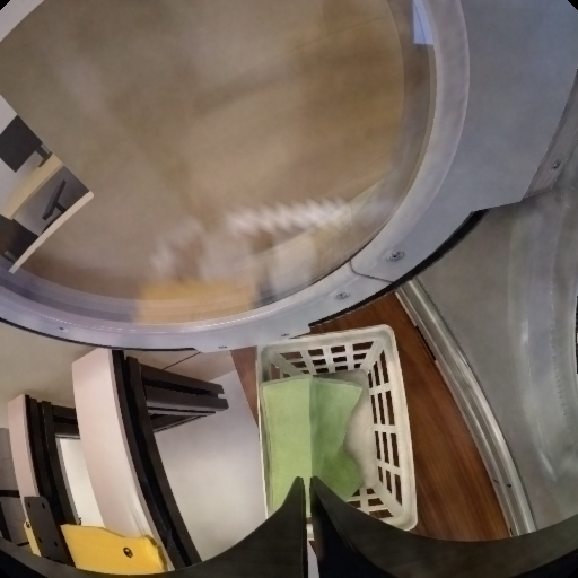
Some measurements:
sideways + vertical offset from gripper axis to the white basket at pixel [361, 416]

55 mm to the right; 63 mm down.

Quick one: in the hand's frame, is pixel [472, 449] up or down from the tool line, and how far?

82 mm down.

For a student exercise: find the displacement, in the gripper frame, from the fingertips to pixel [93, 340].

118 mm to the left; 39 mm up; 46 mm forward.

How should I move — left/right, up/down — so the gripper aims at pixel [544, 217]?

94 mm to the right; 110 mm up.

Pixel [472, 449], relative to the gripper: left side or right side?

Right.

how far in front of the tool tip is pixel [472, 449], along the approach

59 mm.

